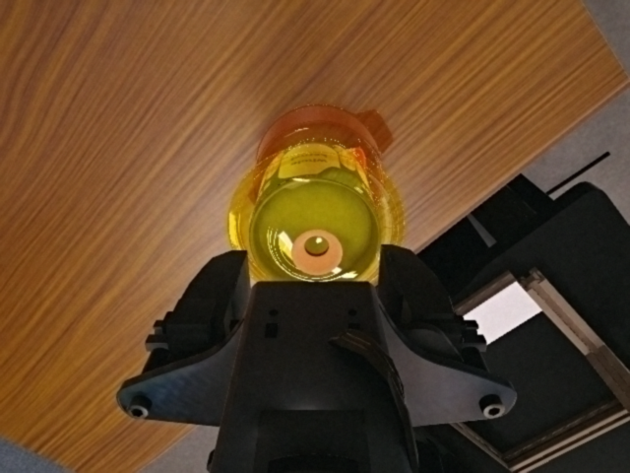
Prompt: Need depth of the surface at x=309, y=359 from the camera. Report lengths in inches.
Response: 3.0 inches

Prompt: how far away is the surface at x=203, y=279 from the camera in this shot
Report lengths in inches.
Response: 5.6 inches

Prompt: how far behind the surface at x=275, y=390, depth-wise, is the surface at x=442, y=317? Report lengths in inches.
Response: 2.0 inches

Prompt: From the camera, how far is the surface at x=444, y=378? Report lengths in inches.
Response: 4.3 inches

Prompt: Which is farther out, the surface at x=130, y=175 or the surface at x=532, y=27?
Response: The surface at x=130, y=175

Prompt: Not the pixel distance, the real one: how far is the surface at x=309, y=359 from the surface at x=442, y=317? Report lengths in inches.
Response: 2.3 inches

